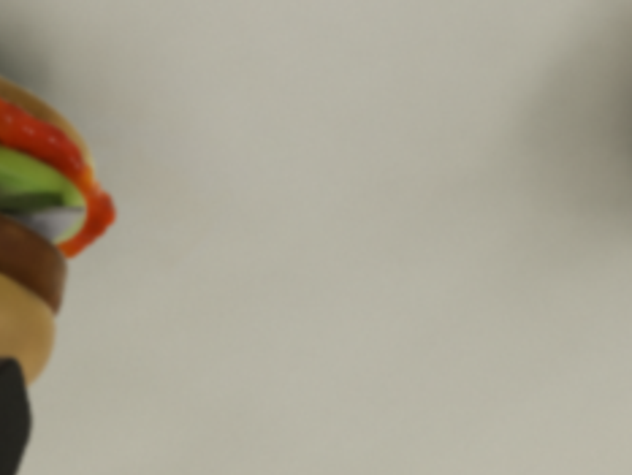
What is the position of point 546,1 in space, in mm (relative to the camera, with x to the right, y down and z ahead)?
(60, -61, 233)

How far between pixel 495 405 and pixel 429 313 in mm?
99

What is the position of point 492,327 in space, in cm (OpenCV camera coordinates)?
(7.0, 3.5, 36.4)

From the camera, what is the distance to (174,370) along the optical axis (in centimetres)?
33.8

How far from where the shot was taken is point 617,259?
1.128ft

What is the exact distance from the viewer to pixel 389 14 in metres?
0.227

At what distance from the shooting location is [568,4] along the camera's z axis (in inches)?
9.28

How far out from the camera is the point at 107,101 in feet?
0.757

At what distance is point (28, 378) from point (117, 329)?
122 millimetres

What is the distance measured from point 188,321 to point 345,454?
0.474ft

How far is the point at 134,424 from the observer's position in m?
0.363

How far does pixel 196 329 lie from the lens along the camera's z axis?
1.050 feet

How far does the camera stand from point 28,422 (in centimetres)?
10.9

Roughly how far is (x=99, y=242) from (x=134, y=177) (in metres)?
0.029

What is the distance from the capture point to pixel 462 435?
0.441m

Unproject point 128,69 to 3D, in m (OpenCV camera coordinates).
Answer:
(-0.045, -0.041, 0.224)
